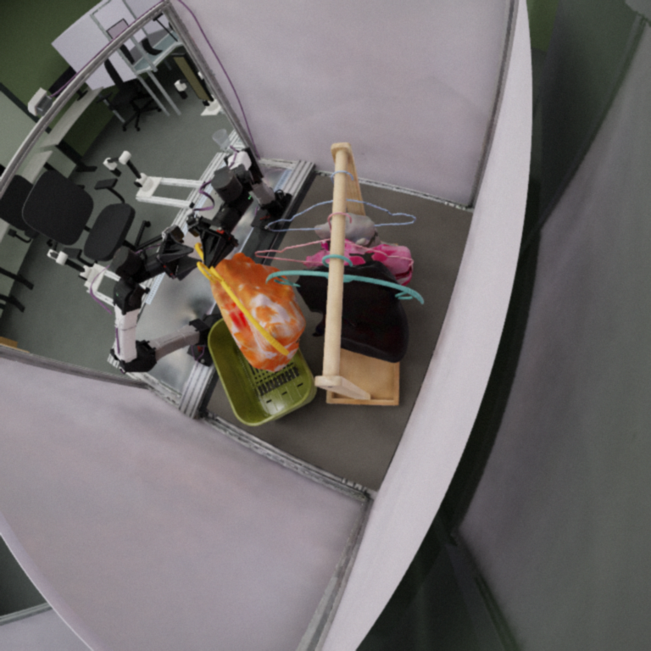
At what distance from the camera does the teal hanger at (x=412, y=292) appear, in inches? Answer in JSON.
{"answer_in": 27.9}
Tell me the distance from the viewpoint to point (x=161, y=601). Answer in inches. Answer in JSON.
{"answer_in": 10.6}
How far from the camera would you say the yellow hanger at (x=269, y=339) is, in inches? Answer in JSON.
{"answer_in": 27.2}
Along the viewing direction, how far away is the green plastic basket at (x=235, y=384), in inches? Answer in JSON.
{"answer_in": 43.0}
